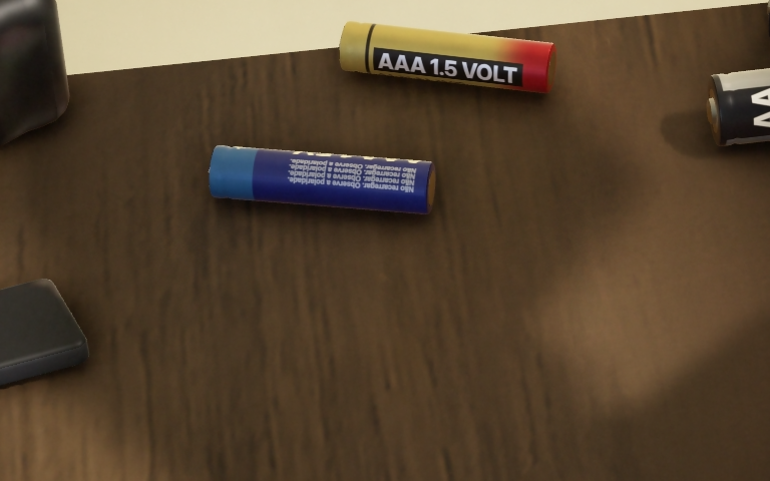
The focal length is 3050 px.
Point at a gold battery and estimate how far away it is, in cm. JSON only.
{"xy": [533, 63], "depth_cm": 61.4}
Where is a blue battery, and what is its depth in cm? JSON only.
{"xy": [367, 173], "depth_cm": 59.0}
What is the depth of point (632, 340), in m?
0.57
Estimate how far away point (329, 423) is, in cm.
55.5
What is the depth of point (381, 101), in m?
0.62
